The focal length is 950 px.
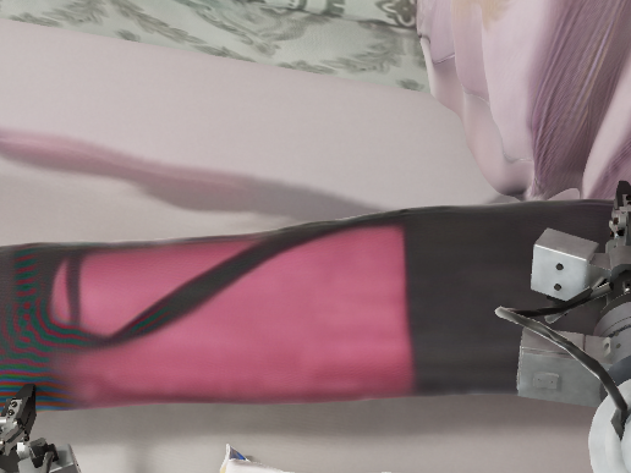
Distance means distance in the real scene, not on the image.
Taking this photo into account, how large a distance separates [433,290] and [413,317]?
3.0cm

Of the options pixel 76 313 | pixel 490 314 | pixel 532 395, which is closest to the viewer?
pixel 532 395

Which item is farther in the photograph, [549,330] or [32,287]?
[32,287]

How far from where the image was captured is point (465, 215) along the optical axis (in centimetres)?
88.1

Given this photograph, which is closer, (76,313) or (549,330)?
(549,330)

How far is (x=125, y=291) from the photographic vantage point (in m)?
0.894

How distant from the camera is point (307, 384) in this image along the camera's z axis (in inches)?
34.59

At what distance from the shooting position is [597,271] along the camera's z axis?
702mm

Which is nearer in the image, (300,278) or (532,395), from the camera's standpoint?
(532,395)

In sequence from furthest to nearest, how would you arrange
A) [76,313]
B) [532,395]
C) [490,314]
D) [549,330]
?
[76,313], [490,314], [532,395], [549,330]

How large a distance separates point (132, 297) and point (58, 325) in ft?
0.251

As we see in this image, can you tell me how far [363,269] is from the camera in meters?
0.860

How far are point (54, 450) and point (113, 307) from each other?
5.97 inches

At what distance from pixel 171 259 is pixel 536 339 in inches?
15.63

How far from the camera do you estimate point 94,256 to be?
3.060 feet

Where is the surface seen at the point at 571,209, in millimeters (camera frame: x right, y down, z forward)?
(234, -25, 865)

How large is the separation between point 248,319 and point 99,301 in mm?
146

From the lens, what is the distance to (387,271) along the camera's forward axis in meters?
0.861

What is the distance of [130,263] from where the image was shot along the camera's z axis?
0.917 meters

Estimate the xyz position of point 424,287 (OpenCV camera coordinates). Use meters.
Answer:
(0.098, 0.046, 0.850)

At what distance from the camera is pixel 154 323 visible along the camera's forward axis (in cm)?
88.5

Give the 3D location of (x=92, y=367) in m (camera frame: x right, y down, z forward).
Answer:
(-0.208, 0.122, 0.899)

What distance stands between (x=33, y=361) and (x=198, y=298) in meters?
0.166
